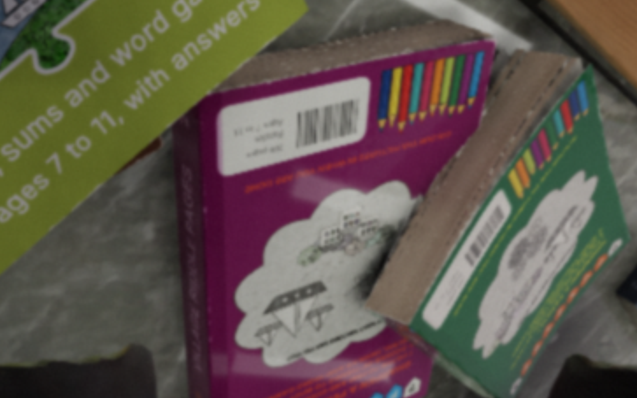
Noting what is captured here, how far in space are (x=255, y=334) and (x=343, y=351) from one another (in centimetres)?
5.6

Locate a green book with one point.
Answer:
[443, 293]

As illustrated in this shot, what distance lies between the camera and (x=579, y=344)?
554mm

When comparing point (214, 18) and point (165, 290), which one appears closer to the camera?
point (214, 18)

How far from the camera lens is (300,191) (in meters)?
0.268

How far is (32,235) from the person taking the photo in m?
0.193

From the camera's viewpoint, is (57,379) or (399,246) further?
(399,246)

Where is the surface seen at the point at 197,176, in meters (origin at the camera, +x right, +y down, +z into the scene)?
(-0.041, -0.008, 0.242)

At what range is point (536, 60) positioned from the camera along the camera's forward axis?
31.1 cm

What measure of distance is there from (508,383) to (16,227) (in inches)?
12.62

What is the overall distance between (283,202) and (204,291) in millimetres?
45

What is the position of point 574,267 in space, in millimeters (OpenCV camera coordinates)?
(147, 40, 421)

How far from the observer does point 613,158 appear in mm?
452

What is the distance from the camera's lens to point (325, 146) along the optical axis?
26.5cm

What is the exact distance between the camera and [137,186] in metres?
0.254

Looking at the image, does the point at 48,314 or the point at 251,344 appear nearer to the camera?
the point at 48,314

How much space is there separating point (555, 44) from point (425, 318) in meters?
0.159

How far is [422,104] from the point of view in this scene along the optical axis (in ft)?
0.933

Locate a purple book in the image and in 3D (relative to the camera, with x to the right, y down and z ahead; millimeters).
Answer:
(288, 358), at (-13, 70, 307)
